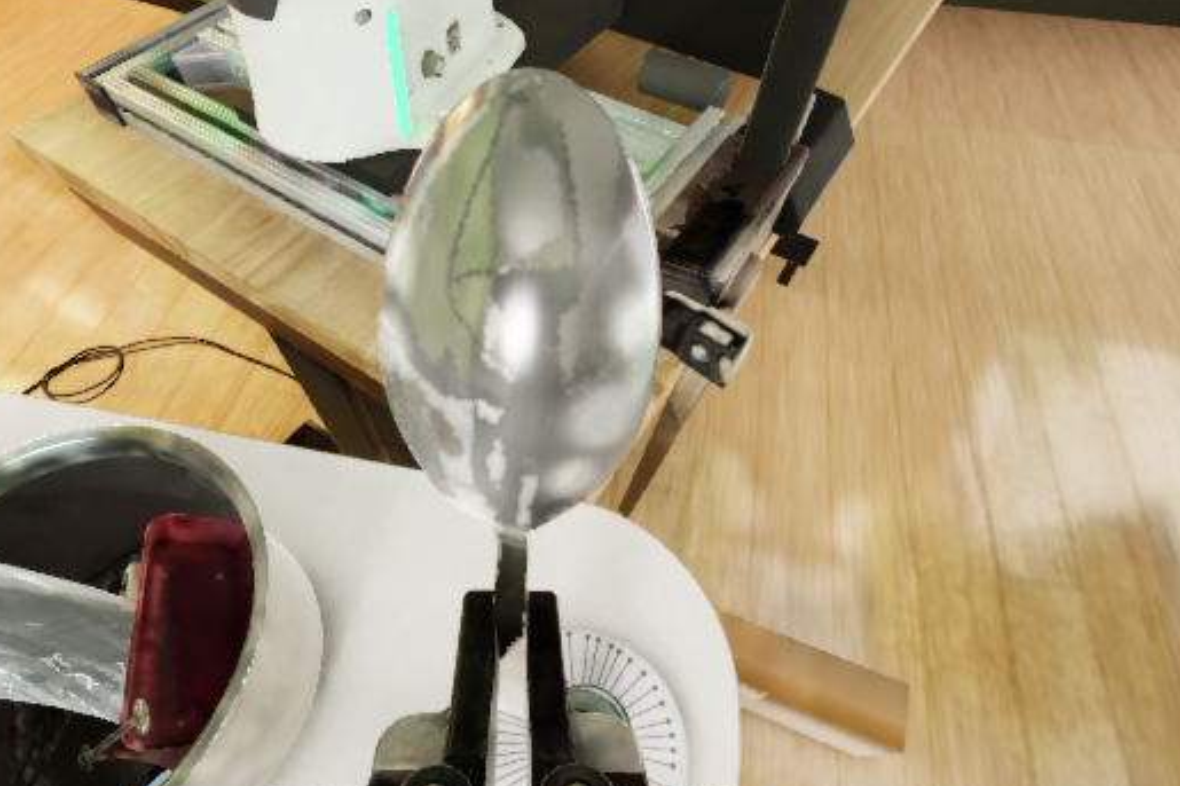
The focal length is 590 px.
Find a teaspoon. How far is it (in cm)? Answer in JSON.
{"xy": [525, 406], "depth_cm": 6.1}
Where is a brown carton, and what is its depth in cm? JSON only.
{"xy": [864, 697], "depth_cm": 82.2}
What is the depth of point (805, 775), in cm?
89.9
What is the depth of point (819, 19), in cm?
31.5
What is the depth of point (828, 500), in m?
1.130
